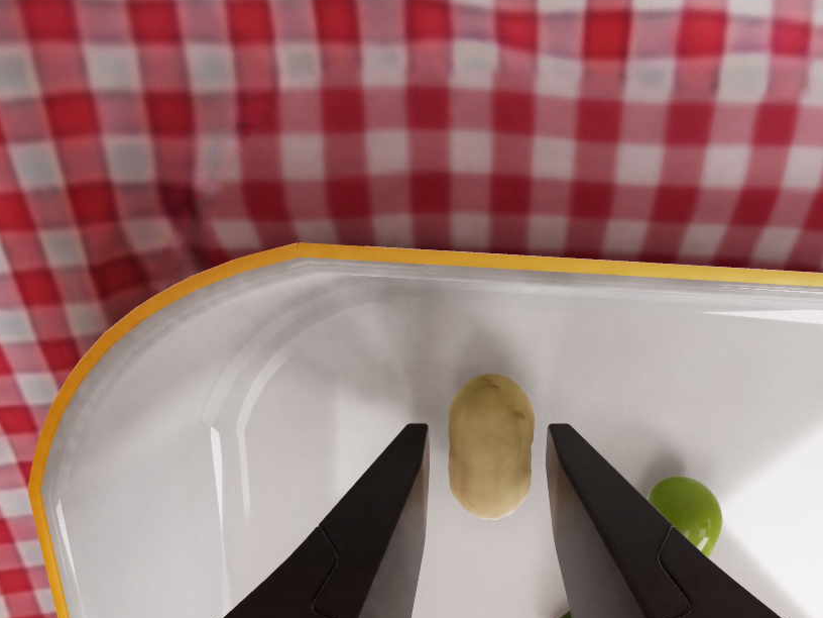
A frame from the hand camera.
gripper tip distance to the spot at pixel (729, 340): 2.1 in
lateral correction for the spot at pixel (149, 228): left
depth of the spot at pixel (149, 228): 4.2 in
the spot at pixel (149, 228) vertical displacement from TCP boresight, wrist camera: 1.7 in up
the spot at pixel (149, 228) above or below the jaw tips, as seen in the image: above
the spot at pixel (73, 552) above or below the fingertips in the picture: below
